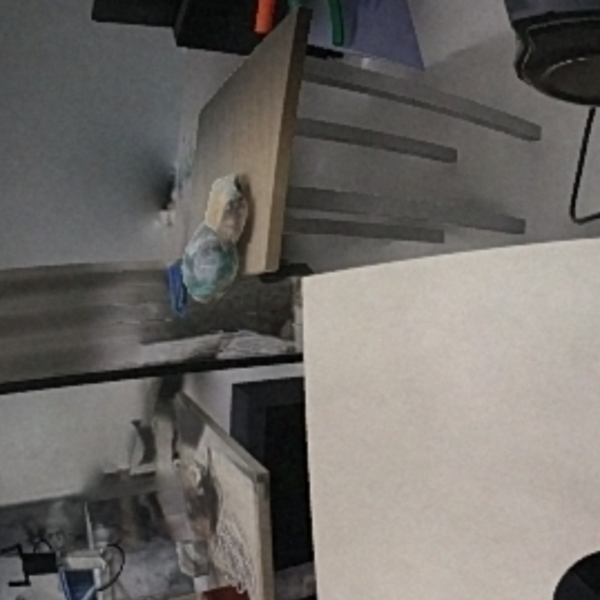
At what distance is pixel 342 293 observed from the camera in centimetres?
60.9

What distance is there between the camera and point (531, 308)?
36.4 centimetres

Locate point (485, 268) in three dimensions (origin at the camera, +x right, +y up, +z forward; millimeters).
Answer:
(147, 28, 409)

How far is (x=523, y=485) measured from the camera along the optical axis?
0.36 metres

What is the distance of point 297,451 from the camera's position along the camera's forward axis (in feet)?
5.08

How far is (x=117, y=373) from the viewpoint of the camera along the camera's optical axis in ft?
5.11

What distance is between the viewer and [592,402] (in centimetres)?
31.3

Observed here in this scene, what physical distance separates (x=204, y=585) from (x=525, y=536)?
1258 millimetres

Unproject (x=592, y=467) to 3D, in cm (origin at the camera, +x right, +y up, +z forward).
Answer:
(19.8, -10.9, 30.9)

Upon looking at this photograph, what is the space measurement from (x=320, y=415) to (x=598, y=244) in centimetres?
43.4

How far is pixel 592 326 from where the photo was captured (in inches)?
12.44

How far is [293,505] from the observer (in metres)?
1.55

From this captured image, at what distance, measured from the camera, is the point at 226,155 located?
102.2 centimetres

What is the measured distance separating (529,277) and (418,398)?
173mm

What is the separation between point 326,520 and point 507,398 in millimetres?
371

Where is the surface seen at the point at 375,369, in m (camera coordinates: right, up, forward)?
(0.079, -0.072, 0.549)
